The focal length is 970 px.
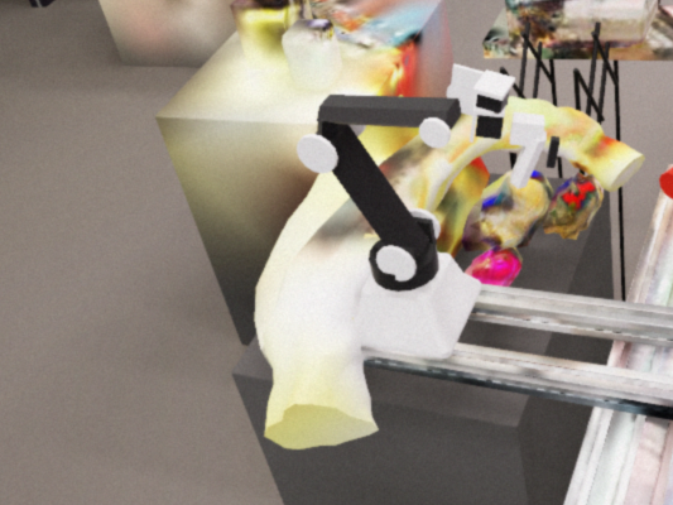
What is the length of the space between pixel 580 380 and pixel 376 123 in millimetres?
313

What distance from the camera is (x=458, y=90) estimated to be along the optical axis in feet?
2.770

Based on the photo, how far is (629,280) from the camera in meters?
2.152

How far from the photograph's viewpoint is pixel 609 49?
143.9 centimetres

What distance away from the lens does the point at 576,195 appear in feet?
3.908

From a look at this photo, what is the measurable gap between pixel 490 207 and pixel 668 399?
367mm

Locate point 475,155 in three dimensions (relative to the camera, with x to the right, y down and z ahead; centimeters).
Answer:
(17.4, -12.1, 122.1)

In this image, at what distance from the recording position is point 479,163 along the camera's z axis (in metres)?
1.382

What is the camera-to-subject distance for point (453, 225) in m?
1.275

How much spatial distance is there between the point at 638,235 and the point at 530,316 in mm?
1332

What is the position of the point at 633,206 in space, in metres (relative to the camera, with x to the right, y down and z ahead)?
(0.716, -0.111, 2.348)

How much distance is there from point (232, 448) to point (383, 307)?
1109mm

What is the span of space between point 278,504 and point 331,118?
45.87 inches

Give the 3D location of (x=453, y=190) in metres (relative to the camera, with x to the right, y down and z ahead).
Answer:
(0.157, -0.083, 1.294)

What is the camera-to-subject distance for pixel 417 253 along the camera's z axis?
96.3 cm

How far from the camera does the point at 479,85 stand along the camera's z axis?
806 mm

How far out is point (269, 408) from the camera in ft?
3.231

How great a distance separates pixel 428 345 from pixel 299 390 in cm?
14.2
